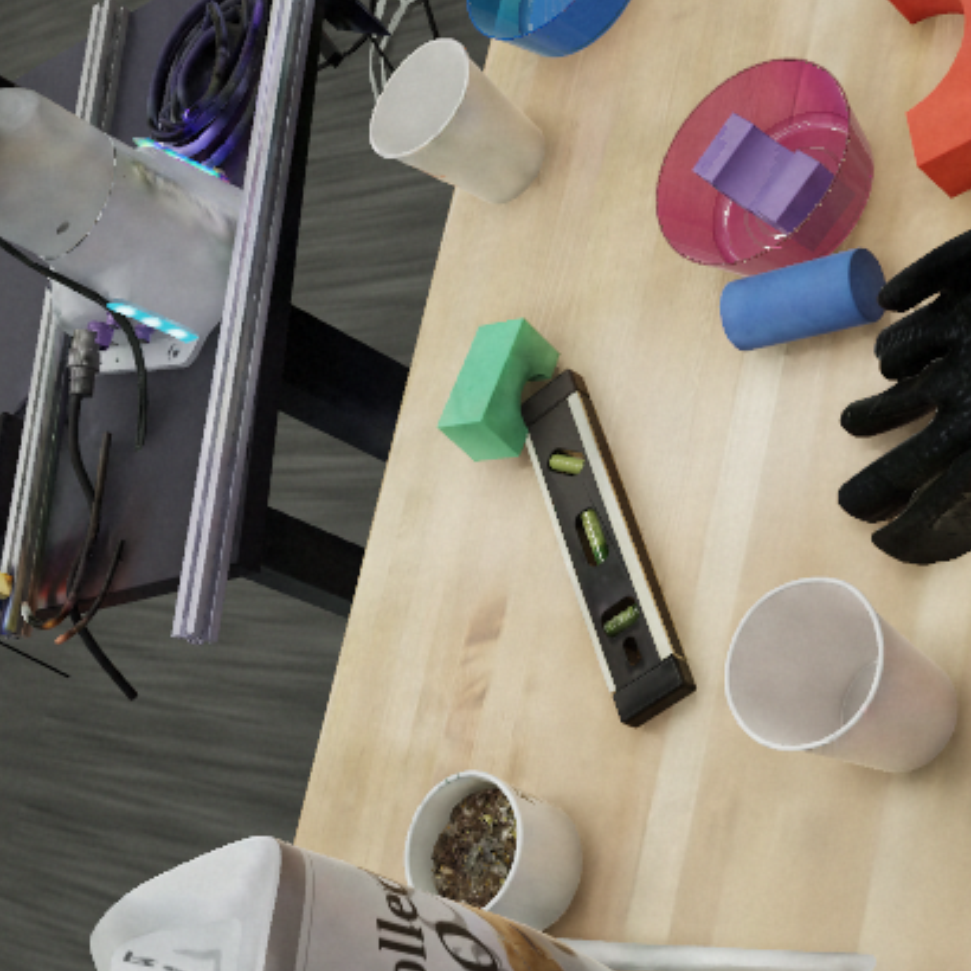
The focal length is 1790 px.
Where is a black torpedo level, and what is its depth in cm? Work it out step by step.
Location: (616, 633)
Endpoints: (566, 561), (641, 535)
Apparent size = sqrt((641 - 566)^2 + (561 - 535)^2) = 79 px
Actual size: about 4.5 cm
Depth = focal length * actual size / apparent size = 1790 * 4.5 / 79 = 102.0 cm
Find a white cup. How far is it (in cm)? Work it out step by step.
Location: (486, 155)
Endpoints: (386, 84), (544, 152)
Apparent size = sqrt((544 - 386)^2 + (152 - 84)^2) = 172 px
Actual size: about 10.8 cm
Depth = focal length * actual size / apparent size = 1790 * 10.8 / 172 = 112.4 cm
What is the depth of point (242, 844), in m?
0.702
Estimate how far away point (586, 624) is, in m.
0.971
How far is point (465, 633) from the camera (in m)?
1.056
